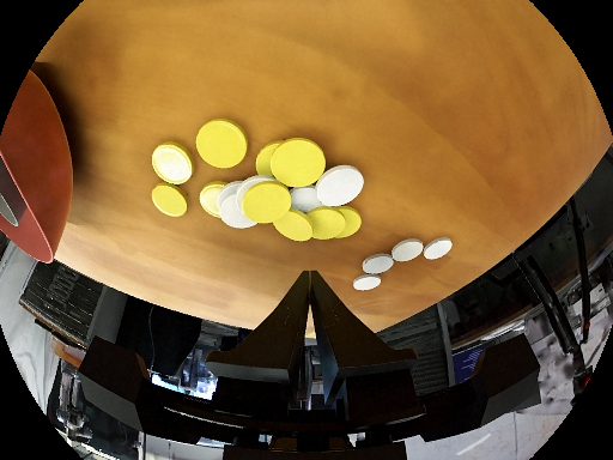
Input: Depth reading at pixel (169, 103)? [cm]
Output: 8.5
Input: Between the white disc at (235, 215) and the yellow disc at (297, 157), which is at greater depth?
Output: white disc
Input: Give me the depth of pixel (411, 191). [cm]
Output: 13.1
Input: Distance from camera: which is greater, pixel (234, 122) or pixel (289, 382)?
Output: pixel (234, 122)
